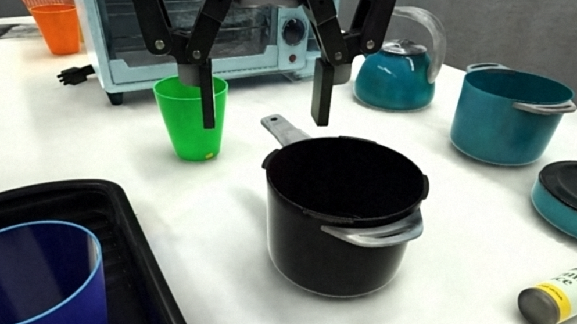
<question>What's the length of the vector from the blue cup at <56, 295> to the black pot at <314, 225>?</question>
<answer>about 17.0 cm</answer>
<question>Estimate how far the small spice jar at <557, 302> lies from the teal pot at <516, 124> in the physical scene.</question>
<answer>about 23.3 cm</answer>
<question>Range to the teal kettle at <404, 86>?</question>
<answer>about 56.1 cm</answer>
